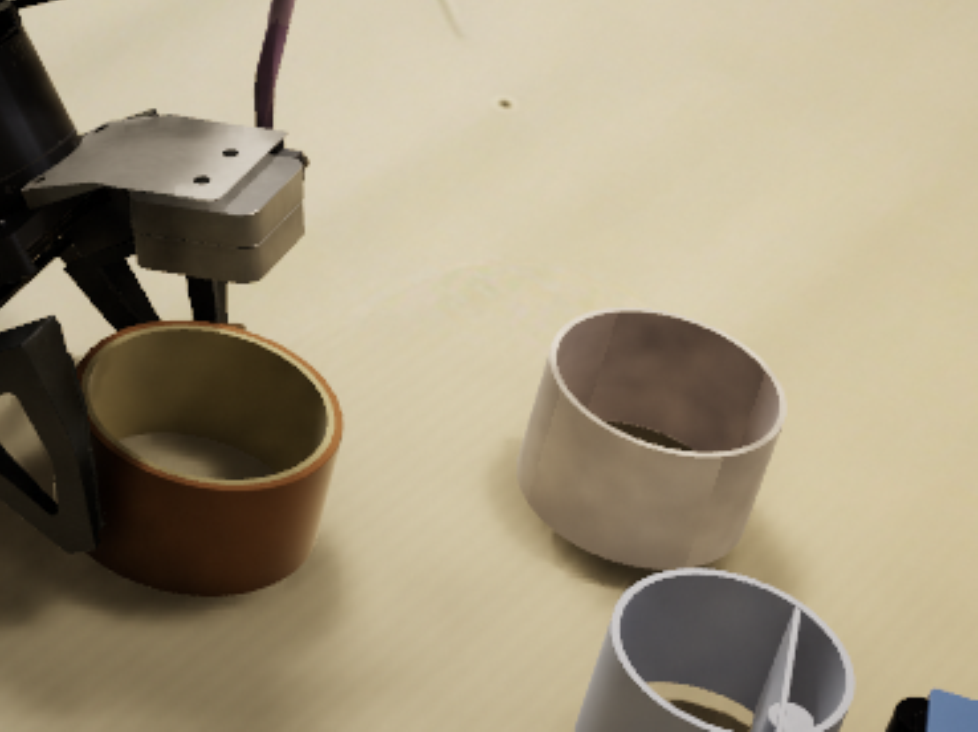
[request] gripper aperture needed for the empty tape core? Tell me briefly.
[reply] 0.08 m wide.
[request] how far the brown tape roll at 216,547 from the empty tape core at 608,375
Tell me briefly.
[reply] roughly 0.18 m
